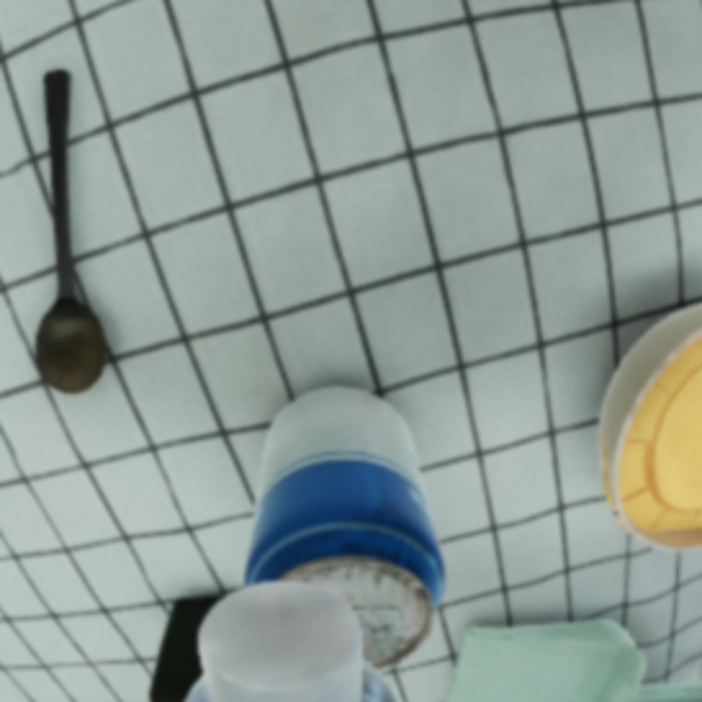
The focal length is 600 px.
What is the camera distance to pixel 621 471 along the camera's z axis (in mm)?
227

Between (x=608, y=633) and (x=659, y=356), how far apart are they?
0.196 m

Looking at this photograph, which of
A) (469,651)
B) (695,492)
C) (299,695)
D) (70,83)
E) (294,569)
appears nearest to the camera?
(299,695)

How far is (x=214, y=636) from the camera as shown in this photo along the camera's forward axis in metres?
0.097

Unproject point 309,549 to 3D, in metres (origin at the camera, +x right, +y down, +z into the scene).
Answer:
(-0.011, 0.056, 0.164)

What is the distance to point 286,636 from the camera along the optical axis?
0.322 feet

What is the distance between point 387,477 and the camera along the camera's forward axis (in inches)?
7.56

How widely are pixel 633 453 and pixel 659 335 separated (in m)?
0.049

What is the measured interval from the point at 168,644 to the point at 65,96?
255 mm

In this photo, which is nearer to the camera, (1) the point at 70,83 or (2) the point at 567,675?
(1) the point at 70,83

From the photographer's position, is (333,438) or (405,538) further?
(333,438)

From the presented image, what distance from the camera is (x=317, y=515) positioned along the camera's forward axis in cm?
17.0

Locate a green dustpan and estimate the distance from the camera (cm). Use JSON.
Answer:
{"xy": [543, 700], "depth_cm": 35.0}

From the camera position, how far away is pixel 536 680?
340mm

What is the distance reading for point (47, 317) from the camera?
23.6 cm

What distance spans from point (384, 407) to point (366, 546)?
8.8 centimetres

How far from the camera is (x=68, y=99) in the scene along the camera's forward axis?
207 millimetres

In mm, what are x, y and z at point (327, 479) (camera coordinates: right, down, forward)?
(-7, 40, 185)
